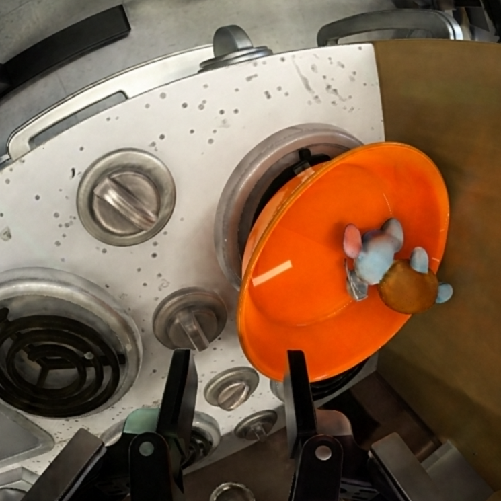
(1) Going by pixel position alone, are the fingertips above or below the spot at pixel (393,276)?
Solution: Below
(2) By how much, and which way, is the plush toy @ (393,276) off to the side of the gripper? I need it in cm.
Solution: Right by 9.4 cm
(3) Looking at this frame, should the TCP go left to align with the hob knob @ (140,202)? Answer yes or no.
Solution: Yes
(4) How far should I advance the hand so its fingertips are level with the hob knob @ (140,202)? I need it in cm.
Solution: 5.7 cm
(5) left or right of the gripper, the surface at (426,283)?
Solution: Right
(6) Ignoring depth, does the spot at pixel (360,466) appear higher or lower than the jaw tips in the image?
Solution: Lower
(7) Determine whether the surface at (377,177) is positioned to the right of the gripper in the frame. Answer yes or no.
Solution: Yes
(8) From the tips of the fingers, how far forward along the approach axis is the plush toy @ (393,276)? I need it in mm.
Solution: 66 mm
